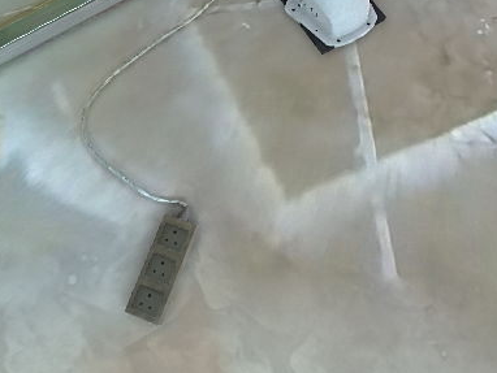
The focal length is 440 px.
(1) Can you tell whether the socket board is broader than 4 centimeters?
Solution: yes
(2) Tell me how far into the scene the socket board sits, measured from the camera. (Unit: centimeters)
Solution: 86.9 centimeters
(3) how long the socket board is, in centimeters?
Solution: 23.7 centimeters
